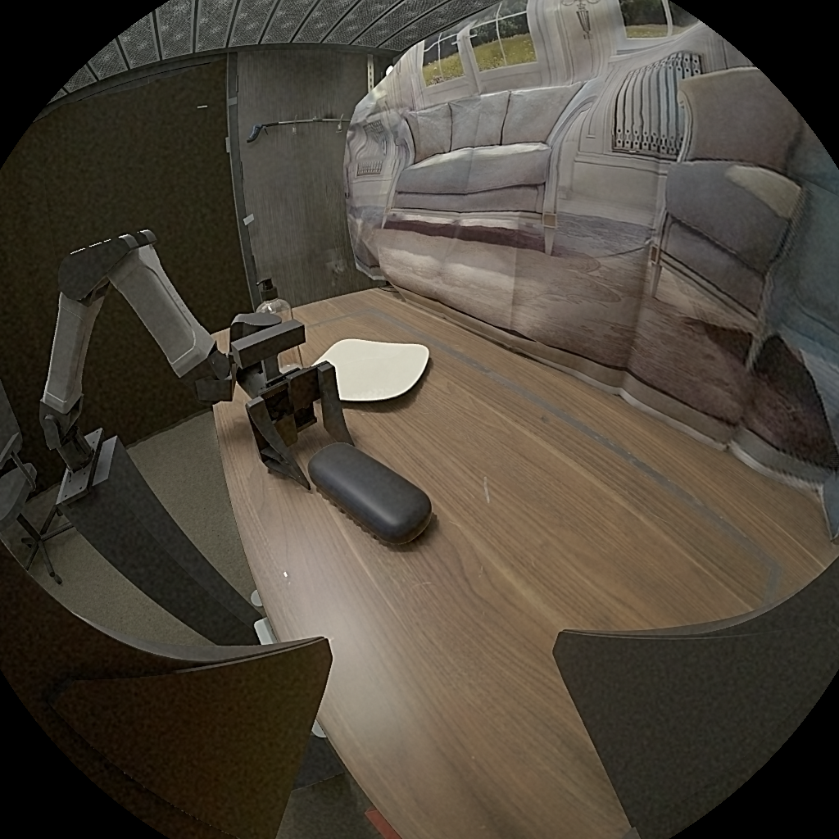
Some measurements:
would 9.2 cm of forward travel leave the gripper short of the glasses case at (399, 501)
Answer yes or no.
yes
am i left of the glasses case
Answer yes or no.
no
left or right of the gripper, the point at (414, 490)?
Relative to the end effector, the point at (414, 490) falls on the left.
What lateral correction lines the TCP up with the point at (454, 692) (cm)?
For the fingers to line up with the point at (454, 692), the hand should shift 2.0 cm to the right.
so is the point at (703, 578) left of the tool tip or what
Answer yes or no.
no
how much up/down does the arm need to go, in the gripper's frame, to face the point at (454, 692) straight on
I need it in cm.
The gripper's vertical error to the point at (454, 692), expressed in its own frame, is 16.5 cm down.
How far ahead of the fingertips is the point at (454, 692), measured along the gripper's pointing direction (cm)?
Projected onto the approach axis, the distance from the fingertips to the point at (454, 692) comes to 8.5 cm.
